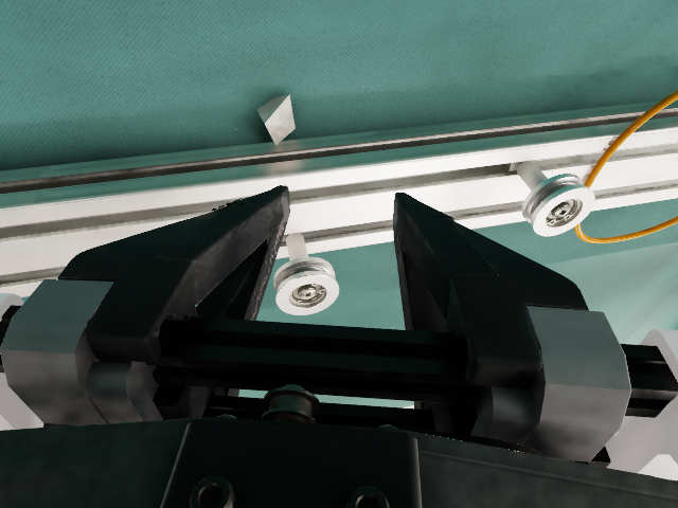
estimated depth of the white trapezoid at <278, 124> (centimeters)	22
more remote of the spot at <297, 7> and the spot at <174, 295>	spot at <297, 7>
depth at the spot at <465, 403> (centimeters)	9
the spot at <538, 13> distance from viewpoint (centimeters)	22
estimated depth of the spot at <644, 417> (centimeters)	9
closer one (the spot at <73, 419>, the spot at <463, 186>)	spot at <73, 419>
